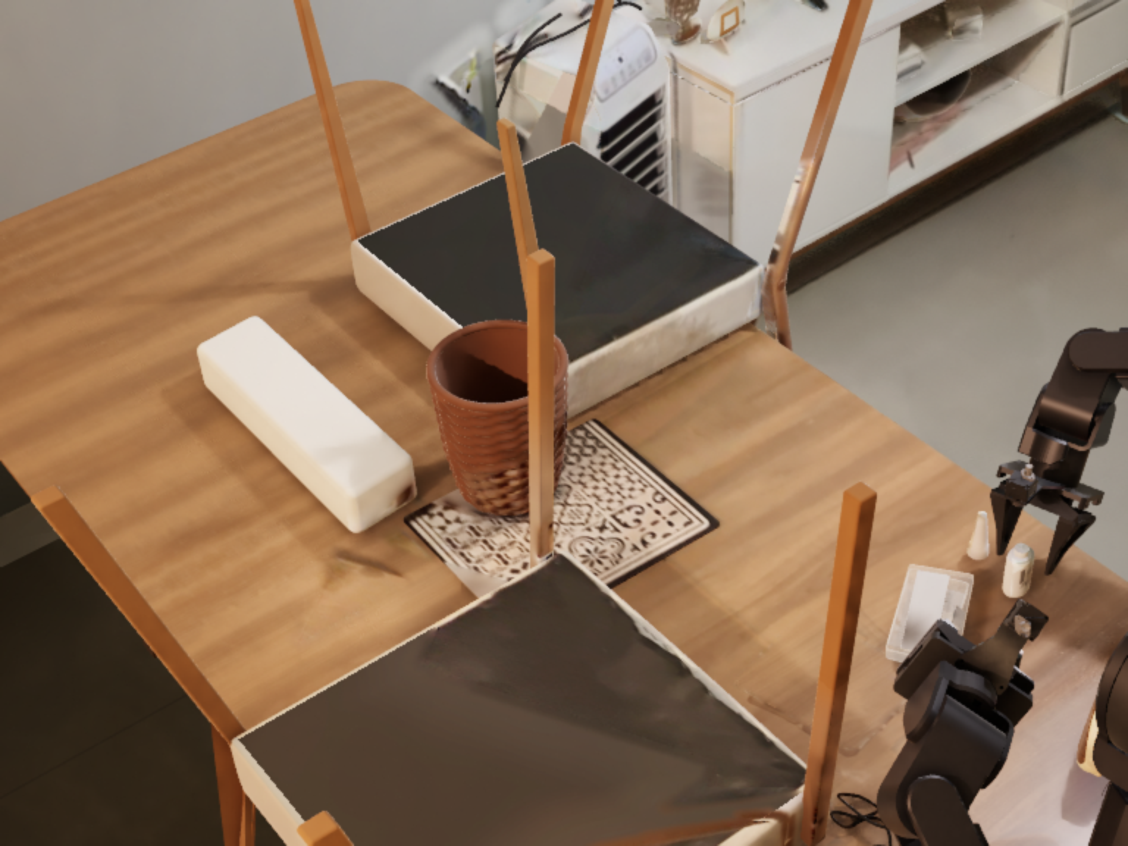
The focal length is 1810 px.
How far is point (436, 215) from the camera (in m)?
2.496
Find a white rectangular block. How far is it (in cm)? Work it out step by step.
Location: (348, 482)
Edge pixels: (274, 453), (337, 390)
Apparent size = sqrt((337 - 274)^2 + (453 - 390)^2) = 89 px
Real size: about 11.1 cm
Depth = focal length * real size / apparent size = 1810 * 11.1 / 89 = 225.7 cm
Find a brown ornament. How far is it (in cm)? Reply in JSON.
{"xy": [677, 12], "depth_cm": 328.3}
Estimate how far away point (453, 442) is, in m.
2.082
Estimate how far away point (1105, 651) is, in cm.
194.5
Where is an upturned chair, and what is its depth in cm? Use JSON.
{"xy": [627, 265], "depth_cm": 238.1}
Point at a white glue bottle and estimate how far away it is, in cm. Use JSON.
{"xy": [1018, 560], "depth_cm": 197.7}
